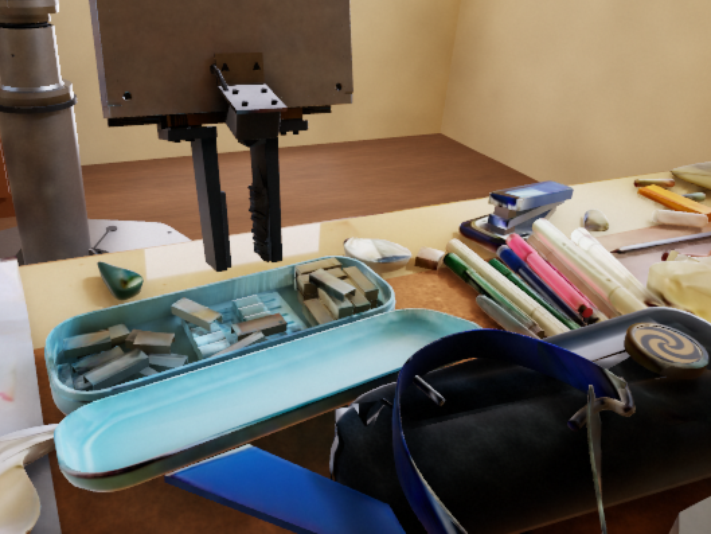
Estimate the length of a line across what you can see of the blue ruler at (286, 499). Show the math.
Actual size ≈ 2.4 cm
Edges: (276, 525), (299, 466)
Size in the image = √((299 − 276)² + (525 − 466)²) = 63 px
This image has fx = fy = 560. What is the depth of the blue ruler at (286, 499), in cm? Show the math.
Distance = focal length × actual size ÷ size in the image = 560 × 2.4 ÷ 63 = 21.3 cm
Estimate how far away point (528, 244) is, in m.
0.474
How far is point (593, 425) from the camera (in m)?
0.222
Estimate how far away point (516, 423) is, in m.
0.235
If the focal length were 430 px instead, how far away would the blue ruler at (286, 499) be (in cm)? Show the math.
Distance = focal length × actual size ÷ size in the image = 430 × 2.4 ÷ 63 = 16.4 cm
